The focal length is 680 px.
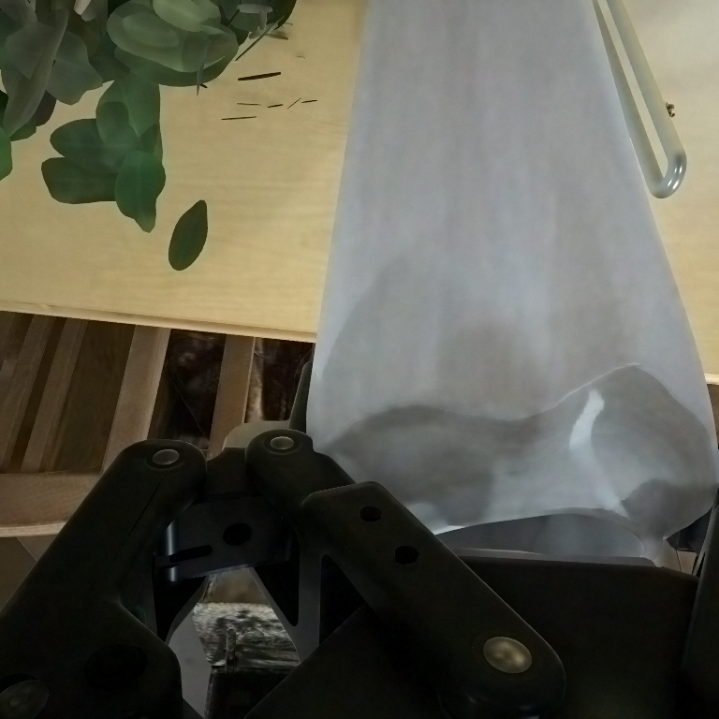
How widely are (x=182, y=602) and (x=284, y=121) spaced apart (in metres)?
0.40

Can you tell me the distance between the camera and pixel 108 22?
0.24 m

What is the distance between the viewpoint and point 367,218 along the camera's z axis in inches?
5.57

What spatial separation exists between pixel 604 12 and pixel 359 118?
0.29 metres

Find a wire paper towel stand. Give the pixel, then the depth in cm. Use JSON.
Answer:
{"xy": [652, 177], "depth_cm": 21.0}

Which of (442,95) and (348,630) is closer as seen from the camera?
(348,630)

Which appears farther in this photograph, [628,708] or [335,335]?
[335,335]

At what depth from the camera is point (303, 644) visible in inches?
4.12

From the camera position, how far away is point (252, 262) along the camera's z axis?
0.56 m

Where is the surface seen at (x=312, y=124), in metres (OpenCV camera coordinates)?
(-0.032, -0.157, 0.456)

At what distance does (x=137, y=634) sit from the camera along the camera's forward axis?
0.07 meters

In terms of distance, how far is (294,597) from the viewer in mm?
114

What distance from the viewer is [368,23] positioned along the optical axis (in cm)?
21.6

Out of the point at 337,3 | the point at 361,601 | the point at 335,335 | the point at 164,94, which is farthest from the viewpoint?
the point at 164,94

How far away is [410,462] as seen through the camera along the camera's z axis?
0.11 meters

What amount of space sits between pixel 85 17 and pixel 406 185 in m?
0.15

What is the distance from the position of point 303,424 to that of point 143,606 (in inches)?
1.81

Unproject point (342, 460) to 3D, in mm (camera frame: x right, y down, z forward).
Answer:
(-3, 17, 113)
